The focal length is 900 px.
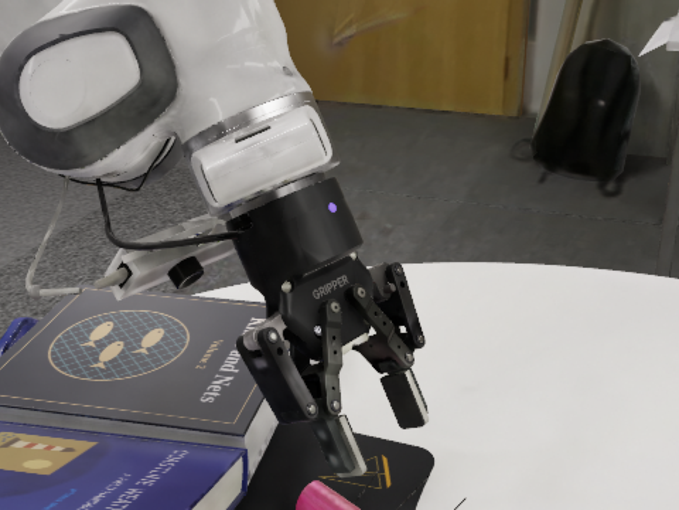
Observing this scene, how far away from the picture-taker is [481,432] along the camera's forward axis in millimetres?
738

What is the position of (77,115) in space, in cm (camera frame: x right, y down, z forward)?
(-14.7, -7.8, 50.0)

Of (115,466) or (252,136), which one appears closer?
(252,136)

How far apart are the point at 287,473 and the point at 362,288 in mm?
204

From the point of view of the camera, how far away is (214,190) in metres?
0.470

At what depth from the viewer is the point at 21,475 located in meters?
0.573

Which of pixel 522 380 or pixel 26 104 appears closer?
pixel 26 104

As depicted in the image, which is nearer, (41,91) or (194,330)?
(41,91)

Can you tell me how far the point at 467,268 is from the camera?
3.353 feet

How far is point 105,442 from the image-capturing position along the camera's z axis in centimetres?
65.2

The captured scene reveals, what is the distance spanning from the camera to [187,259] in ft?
1.897

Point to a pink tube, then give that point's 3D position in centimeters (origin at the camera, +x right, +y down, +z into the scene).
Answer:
(323, 496), at (-1.1, 16.4, 61.4)

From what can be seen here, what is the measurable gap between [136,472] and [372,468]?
7.48 inches

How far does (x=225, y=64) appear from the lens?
0.513 meters

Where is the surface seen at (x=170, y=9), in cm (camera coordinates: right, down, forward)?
(-9.6, -13.9, 51.0)

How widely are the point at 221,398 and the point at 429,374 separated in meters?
0.213

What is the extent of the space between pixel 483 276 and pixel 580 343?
0.163m

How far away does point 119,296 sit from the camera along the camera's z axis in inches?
22.23
